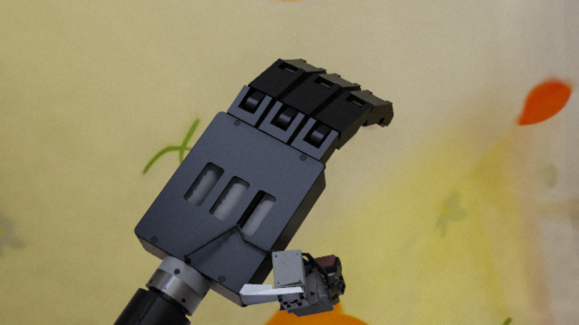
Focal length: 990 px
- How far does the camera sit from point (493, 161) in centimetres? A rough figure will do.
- 109 centimeters
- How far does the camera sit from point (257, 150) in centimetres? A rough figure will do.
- 83 centimeters
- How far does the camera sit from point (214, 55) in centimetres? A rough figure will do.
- 100 centimeters
